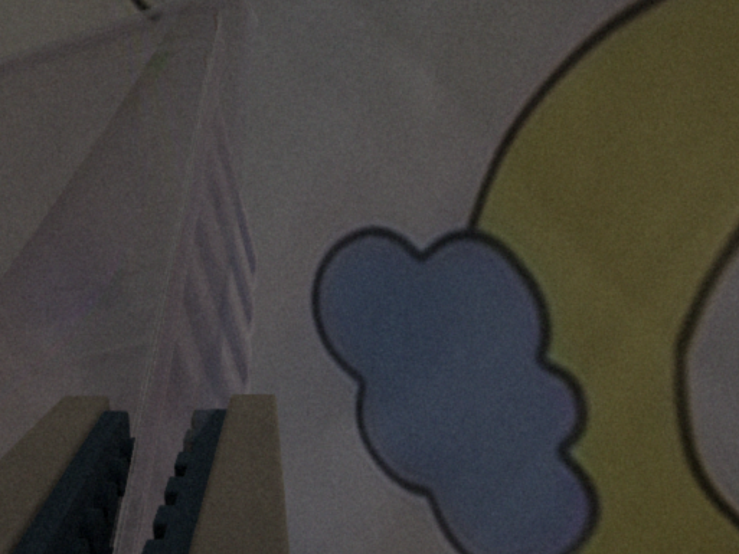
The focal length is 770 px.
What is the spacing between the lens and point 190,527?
4.9 centimetres

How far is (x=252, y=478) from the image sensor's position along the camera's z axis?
2.13 inches

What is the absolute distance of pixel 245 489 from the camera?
52 millimetres

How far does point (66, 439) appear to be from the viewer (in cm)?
5.9

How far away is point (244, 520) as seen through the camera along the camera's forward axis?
0.160 feet

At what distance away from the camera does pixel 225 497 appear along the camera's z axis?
5.1 cm
